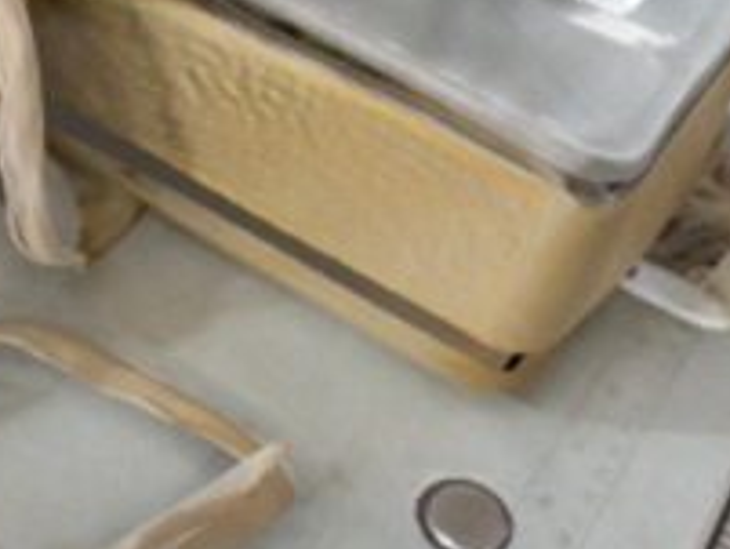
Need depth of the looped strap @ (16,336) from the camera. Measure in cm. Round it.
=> 40 centimetres
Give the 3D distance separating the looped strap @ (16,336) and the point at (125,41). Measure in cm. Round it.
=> 8 centimetres
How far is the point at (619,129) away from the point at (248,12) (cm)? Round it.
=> 10 centimetres
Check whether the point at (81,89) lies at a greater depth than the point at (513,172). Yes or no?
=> yes
